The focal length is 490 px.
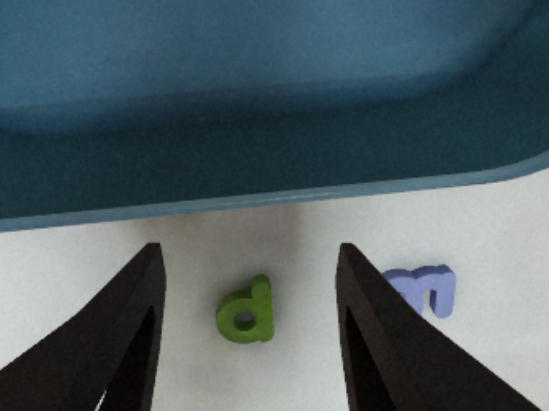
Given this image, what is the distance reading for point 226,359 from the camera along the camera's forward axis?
0.235 metres

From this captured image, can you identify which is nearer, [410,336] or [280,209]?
[410,336]

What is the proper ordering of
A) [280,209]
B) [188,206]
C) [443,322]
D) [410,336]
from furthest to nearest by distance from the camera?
1. [443,322]
2. [280,209]
3. [188,206]
4. [410,336]

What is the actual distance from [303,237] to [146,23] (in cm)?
10.4

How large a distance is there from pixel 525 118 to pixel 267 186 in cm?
8.0

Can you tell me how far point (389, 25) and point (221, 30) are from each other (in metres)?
0.058

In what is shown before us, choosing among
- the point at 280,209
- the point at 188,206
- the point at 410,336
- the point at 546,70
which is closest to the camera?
the point at 410,336

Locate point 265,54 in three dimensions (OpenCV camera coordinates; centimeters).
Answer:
(-0.3, -5.3, 17.2)

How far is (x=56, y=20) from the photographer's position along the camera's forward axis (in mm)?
161

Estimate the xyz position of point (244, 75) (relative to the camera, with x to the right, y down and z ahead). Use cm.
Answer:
(-1.1, -4.6, 17.4)

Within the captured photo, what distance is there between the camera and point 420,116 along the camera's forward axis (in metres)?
0.165

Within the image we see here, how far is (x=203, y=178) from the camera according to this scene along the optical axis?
0.464ft

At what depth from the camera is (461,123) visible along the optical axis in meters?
0.157

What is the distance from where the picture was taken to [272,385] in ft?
0.801

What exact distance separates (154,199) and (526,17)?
0.446ft

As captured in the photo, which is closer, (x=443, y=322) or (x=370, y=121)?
(x=370, y=121)

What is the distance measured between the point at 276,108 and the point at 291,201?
0.054 m

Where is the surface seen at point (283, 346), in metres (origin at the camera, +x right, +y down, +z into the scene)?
(0.004, 0.067, 0.234)

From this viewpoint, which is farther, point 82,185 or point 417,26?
point 417,26

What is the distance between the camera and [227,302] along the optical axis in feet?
0.694

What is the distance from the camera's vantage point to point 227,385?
0.793 feet

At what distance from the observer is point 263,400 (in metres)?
0.248

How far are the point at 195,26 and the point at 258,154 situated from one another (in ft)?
0.171
